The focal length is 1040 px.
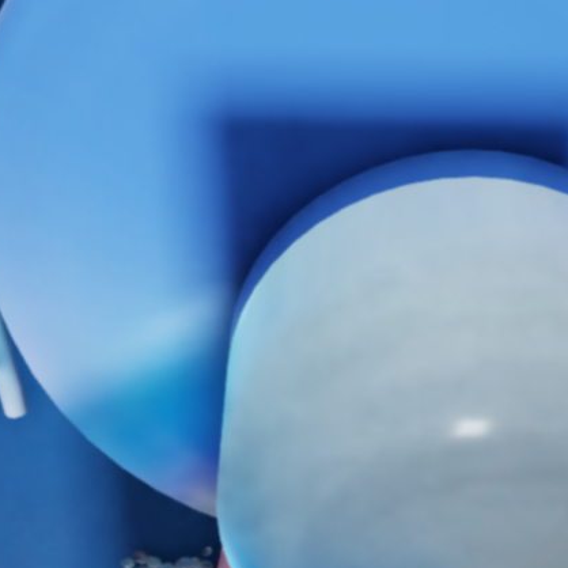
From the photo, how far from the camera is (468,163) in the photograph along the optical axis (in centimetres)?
6.8

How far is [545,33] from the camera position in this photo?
6.7cm

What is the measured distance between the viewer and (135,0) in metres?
0.067

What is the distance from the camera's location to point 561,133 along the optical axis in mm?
69

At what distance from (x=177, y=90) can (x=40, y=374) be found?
0.026m

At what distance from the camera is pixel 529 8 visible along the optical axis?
0.216 ft

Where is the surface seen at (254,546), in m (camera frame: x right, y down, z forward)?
(-0.002, 0.015, 0.059)

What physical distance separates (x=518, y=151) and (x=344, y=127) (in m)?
0.012

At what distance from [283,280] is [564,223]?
18 millimetres

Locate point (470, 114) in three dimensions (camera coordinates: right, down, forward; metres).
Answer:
(0.012, -0.011, 0.069)

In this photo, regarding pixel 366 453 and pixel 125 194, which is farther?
pixel 125 194

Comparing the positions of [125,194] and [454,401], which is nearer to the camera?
[454,401]

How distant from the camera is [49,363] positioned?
3.20 inches

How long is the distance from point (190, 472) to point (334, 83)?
3.5 cm

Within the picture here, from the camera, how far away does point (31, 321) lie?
0.261 ft

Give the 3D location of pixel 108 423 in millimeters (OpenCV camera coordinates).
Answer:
(-14, 11, 84)

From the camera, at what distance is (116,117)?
0.071 m

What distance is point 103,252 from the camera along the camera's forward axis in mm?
76
